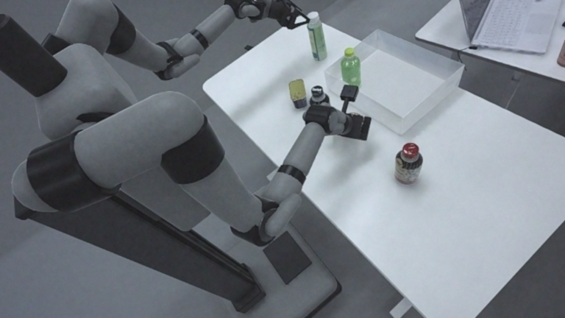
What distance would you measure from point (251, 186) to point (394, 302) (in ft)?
3.292

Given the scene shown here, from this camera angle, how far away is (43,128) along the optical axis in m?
0.398

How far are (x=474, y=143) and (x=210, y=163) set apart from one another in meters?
0.757

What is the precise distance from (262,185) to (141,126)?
60.47 inches

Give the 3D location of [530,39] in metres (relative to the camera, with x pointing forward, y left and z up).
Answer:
(1.086, -0.906, 0.436)

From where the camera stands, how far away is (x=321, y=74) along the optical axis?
1.130m

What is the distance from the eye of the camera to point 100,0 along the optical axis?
54.2cm

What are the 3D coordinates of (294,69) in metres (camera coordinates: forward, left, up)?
(1.186, -0.048, 0.356)

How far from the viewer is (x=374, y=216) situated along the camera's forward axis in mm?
783

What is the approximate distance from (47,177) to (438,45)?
4.431ft

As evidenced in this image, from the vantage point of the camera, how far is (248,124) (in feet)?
3.564

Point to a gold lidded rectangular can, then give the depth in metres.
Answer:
[295,88], 1.056 metres

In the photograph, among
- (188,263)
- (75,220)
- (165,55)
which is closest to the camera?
(75,220)

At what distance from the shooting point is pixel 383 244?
2.424 ft

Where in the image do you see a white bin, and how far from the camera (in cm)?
[415,71], 101.5 cm

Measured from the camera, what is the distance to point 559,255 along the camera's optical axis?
1285 mm

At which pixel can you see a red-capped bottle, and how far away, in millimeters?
(405, 167), 736 millimeters

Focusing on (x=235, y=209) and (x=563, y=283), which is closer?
(x=235, y=209)

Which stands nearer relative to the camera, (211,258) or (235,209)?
(235,209)

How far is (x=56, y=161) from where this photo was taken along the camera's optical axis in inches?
13.86

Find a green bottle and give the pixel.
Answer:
[351, 77]
